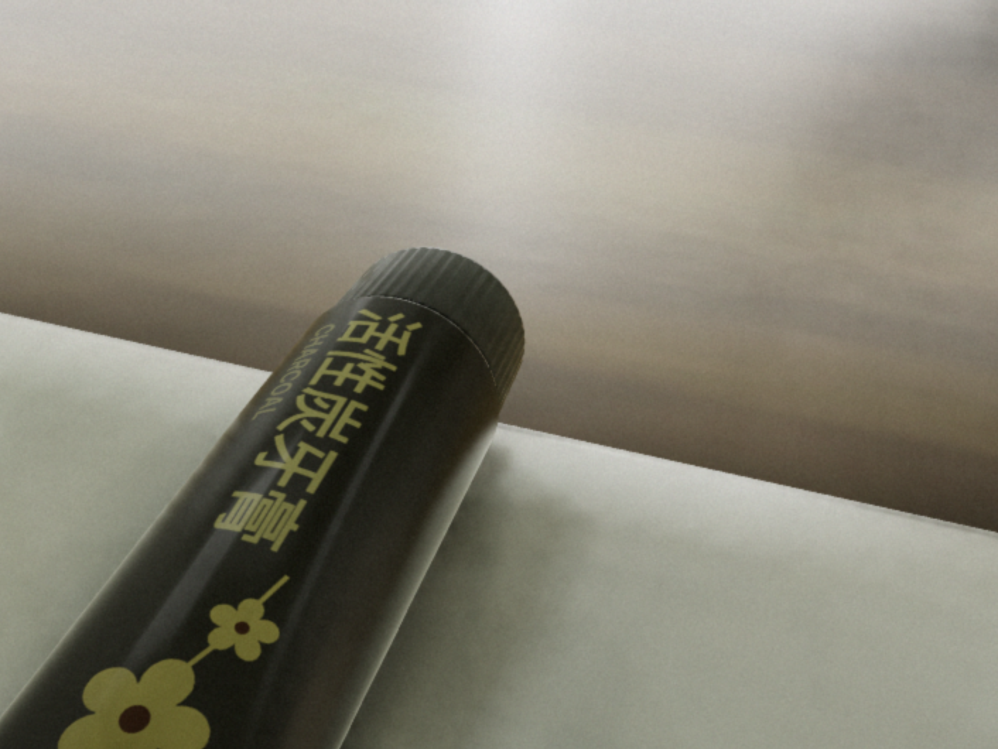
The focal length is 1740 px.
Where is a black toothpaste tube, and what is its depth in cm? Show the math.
Position in the image: (339, 430)
Opposite edges: (144, 533), (360, 703)
Span in the image = sqrt((360 - 144)^2 + (703 - 533)^2) = 275 px
Actual span: about 3.2 cm
Depth = focal length * actual span / span in the image = 1740 * 3.2 / 275 = 20.2 cm
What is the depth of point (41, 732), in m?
0.175
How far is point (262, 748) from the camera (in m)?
0.174
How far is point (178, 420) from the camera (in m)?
0.262
